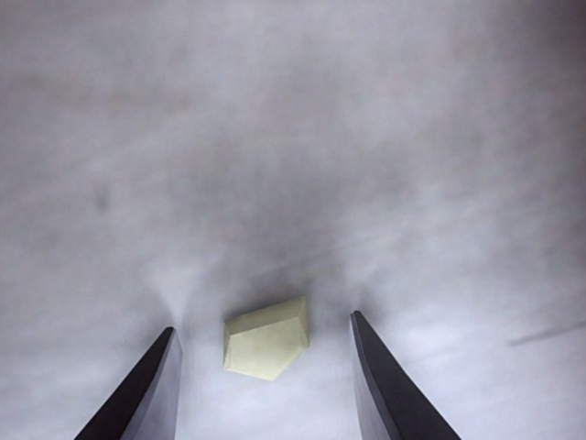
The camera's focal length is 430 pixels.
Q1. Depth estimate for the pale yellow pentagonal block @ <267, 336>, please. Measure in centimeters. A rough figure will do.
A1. Maybe 11 centimeters.

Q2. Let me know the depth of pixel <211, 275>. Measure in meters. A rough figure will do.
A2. Somewhere near 0.11 meters.

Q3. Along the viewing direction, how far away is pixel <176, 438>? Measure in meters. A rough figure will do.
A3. Estimated at 0.12 meters.

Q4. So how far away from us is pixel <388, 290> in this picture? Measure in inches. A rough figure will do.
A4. 4 inches, roughly.

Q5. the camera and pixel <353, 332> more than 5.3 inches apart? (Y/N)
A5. N.

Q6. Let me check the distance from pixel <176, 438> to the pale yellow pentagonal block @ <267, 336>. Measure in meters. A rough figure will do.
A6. Around 0.04 meters.

